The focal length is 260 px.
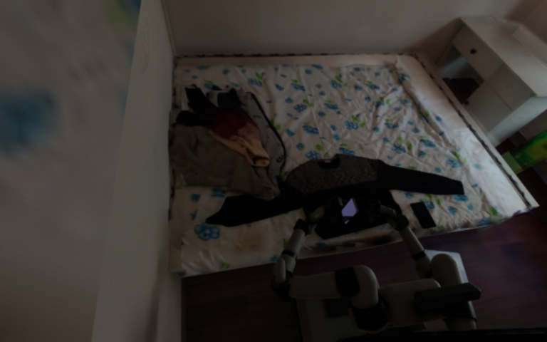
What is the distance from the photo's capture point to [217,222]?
128.7cm

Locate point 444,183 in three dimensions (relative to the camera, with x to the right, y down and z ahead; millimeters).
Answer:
(1020, 75, 1581)

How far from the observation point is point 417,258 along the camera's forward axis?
1.189 m

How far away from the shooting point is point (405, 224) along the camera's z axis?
1.235 metres

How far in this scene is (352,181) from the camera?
1511 mm

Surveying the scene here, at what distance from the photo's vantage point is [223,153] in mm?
1421

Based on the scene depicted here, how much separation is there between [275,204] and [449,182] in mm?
1077

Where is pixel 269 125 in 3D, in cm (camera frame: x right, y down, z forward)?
(-2.5, -28.9, 166.3)

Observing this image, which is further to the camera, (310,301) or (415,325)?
(310,301)

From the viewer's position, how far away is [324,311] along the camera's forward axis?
1343 millimetres

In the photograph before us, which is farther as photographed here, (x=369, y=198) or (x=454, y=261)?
(x=369, y=198)

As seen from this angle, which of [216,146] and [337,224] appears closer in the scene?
[337,224]

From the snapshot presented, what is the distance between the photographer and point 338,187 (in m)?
1.480

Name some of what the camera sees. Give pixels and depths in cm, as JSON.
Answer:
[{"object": "grey garment", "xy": [272, 184], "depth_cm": 138.9}, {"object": "black phone", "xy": [426, 216], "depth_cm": 143.4}]

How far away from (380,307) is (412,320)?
0.335ft

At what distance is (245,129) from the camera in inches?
59.67

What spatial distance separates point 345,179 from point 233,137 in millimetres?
677

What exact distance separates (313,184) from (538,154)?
1.922m
